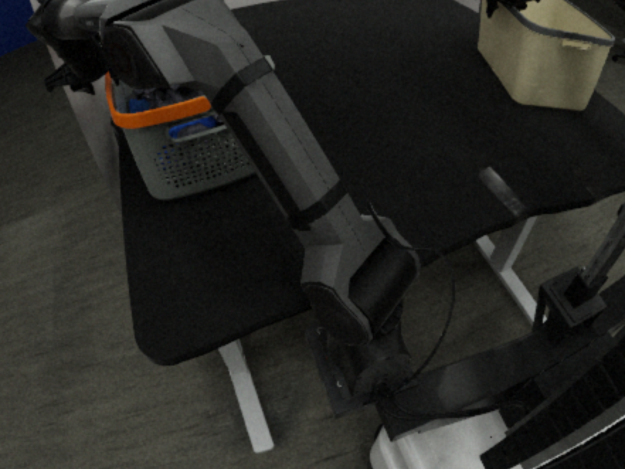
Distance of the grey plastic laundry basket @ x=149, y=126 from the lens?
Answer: ~566mm
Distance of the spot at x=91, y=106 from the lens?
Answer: ~779mm
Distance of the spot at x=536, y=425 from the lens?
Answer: ~401mm
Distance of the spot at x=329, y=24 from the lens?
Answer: ~1182mm
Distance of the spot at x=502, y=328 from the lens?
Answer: ~1330mm
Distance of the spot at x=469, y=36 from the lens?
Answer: ~1130mm
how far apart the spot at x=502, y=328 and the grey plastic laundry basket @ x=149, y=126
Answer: ~1263mm
